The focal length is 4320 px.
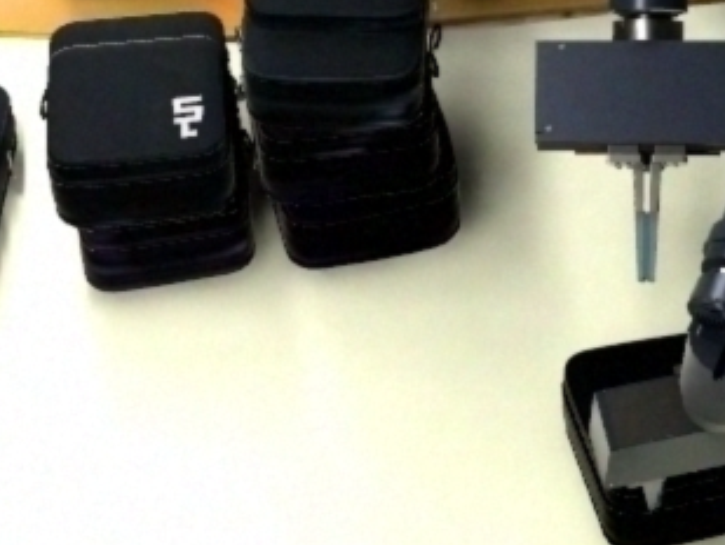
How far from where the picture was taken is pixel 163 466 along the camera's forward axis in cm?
313.3

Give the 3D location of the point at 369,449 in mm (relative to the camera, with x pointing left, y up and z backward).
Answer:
(-5, -128, -3130)

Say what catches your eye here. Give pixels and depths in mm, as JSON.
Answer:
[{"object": "case", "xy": [130, 266], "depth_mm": 3229}]

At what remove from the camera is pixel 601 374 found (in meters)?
3.072

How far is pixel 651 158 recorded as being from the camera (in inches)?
121.84

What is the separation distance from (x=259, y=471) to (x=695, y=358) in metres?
0.504

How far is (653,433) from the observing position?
110.50 inches

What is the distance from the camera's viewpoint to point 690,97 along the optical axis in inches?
121.69

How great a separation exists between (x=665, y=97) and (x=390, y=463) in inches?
12.95

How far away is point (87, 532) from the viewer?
3097 millimetres

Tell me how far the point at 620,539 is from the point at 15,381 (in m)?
0.479

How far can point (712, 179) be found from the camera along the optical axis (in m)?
3.288

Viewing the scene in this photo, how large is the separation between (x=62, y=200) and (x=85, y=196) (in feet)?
0.070

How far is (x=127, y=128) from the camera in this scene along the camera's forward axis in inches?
124.94

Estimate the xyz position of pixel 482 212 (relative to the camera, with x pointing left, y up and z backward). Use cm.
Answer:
(-9.1, 4.5, -328.2)
